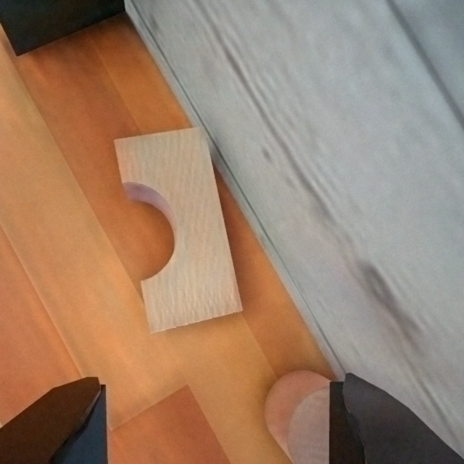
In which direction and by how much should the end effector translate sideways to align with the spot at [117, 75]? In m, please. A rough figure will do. Left 0.04 metres
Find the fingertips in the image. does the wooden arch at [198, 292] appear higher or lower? Higher
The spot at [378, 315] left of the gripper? No
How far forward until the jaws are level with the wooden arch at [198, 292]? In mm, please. 35 millimetres
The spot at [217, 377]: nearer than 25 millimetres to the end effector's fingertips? No
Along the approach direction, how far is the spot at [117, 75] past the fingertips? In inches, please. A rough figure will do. 3 inches
